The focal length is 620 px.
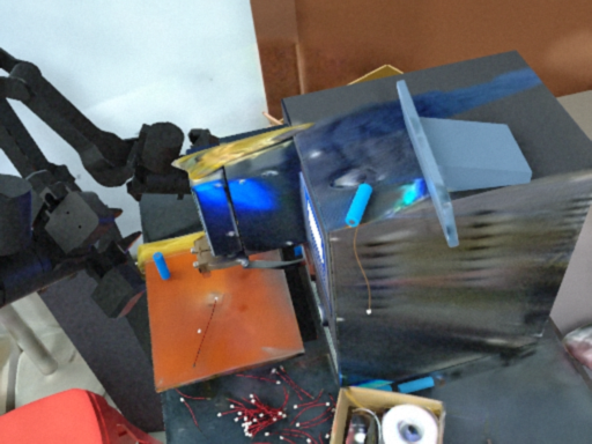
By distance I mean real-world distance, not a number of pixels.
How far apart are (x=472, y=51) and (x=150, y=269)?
3.120 ft

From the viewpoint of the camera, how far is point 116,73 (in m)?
1.308

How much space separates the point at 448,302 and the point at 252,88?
81.2cm

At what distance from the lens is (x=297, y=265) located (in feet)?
2.775

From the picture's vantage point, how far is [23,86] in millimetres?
878

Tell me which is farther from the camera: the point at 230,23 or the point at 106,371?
the point at 106,371

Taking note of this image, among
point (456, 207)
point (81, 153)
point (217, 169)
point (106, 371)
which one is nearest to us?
point (456, 207)

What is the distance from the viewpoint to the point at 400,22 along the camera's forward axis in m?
1.362

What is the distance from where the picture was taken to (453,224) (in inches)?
21.91

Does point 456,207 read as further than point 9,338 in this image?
No

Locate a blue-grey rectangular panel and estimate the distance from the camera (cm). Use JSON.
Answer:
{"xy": [427, 160], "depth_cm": 57.4}

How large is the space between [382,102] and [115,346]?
2.868 ft

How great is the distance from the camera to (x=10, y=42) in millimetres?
1211

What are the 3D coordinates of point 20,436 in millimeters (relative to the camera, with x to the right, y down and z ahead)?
(-537, 418, 1200)

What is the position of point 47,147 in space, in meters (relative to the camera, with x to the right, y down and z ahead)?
(-0.565, -0.170, 1.404)

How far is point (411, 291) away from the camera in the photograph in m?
0.730

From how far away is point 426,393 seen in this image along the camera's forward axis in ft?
2.896

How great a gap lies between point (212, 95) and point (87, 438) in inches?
30.14
